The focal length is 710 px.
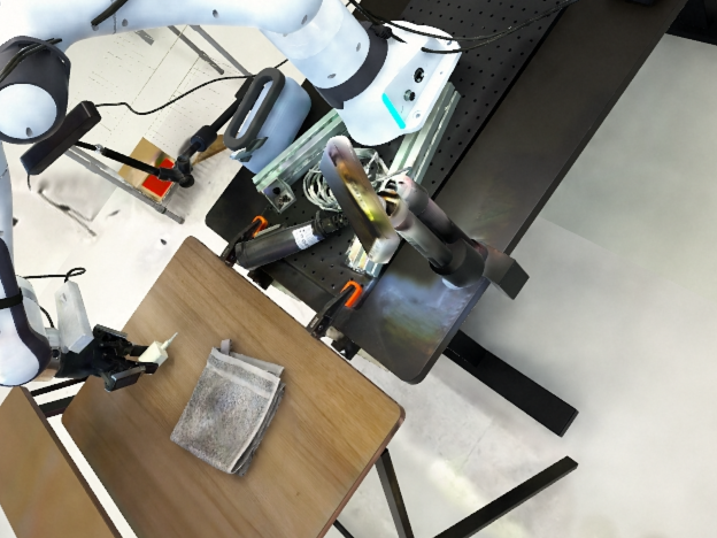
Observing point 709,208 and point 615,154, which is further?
point 615,154

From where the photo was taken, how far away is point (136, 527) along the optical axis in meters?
1.193

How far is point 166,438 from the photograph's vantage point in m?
1.233

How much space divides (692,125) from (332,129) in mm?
978

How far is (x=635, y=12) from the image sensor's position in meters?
1.062

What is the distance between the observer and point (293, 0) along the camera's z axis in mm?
818

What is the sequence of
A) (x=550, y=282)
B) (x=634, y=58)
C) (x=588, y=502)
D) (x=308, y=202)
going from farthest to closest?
(x=550, y=282), (x=588, y=502), (x=308, y=202), (x=634, y=58)

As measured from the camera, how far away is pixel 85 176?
118.87 inches

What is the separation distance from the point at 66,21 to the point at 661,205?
1.371m

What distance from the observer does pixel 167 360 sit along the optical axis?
130.5 centimetres

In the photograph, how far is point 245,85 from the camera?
1.394 m

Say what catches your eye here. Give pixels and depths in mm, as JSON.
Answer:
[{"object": "gray towel", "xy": [237, 385], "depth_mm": 1160}, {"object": "white charger", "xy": [153, 354], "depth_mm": 1270}, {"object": "light blue rounded shell", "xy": [260, 131], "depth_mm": 1270}]

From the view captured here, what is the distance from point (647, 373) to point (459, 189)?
0.736 m

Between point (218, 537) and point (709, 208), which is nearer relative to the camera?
point (218, 537)

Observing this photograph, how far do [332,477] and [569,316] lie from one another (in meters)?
0.866

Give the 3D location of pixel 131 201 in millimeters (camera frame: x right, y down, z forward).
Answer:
(-893, -264, 2777)

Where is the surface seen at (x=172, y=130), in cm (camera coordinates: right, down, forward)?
(-74.0, -55.2, 281.4)

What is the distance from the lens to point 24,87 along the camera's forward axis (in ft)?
2.491
